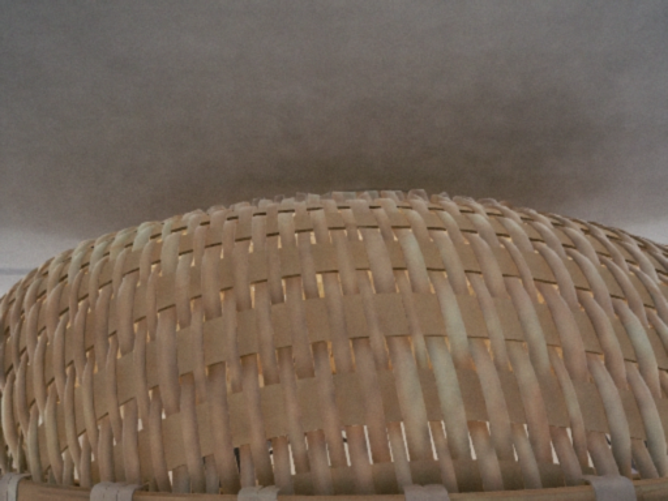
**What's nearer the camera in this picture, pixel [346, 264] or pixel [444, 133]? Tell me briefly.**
That would be pixel [346, 264].

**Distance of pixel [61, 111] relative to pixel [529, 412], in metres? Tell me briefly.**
They're about 0.102 m apart.

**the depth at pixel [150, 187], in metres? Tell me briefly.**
Depth: 0.184 m.

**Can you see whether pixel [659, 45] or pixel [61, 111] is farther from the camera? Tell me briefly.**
My answer is pixel [61, 111].

